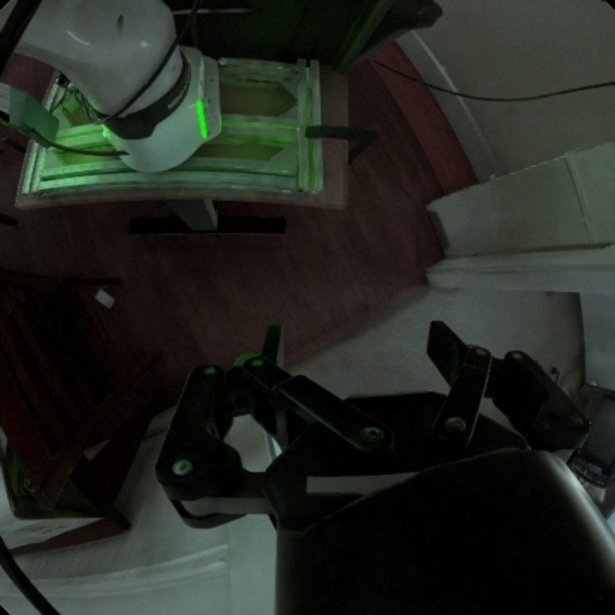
Input: In the image from the wrist camera, what shift lines the gripper up on pixel (261,537)?
Output: left 9.7 cm; down 38.0 cm
Input: What's the range from the camera to pixel (261,537)?
Output: 35.2 cm
Input: Where's pixel (160,117) relative to the claw, left or right?
Output: left
Input: how should u move the fingers to reach pixel (157,162) (side, height, depth)
Output: left 22.6 cm; up 13.9 cm; forward 22.7 cm
